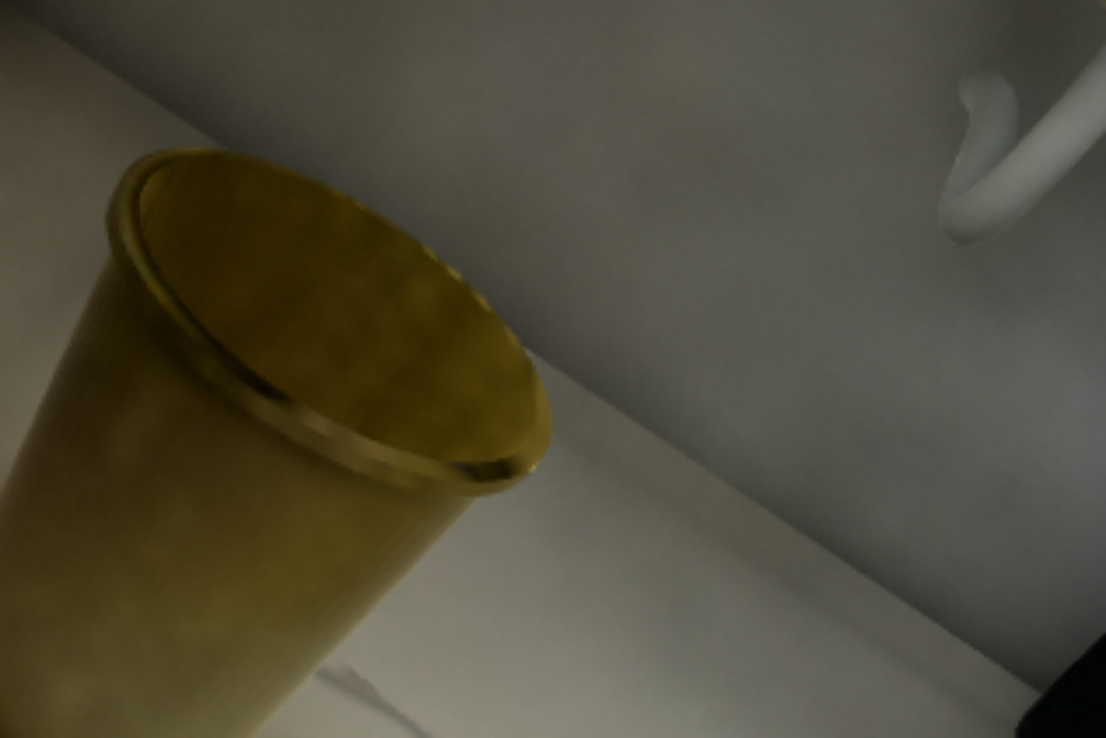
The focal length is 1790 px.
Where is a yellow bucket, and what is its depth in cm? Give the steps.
Pixel: (176, 407)
Endpoints: (66, 346), (353, 632)
Span in pixels = sqrt((353 - 66)^2 + (632 - 346)^2) = 405 px
Actual span: about 20.4 cm
Distance = focal length * actual span / span in pixels = 1790 * 20.4 / 405 = 90.2 cm
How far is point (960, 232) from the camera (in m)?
1.370
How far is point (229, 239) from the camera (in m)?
0.991
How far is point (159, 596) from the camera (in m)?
0.881
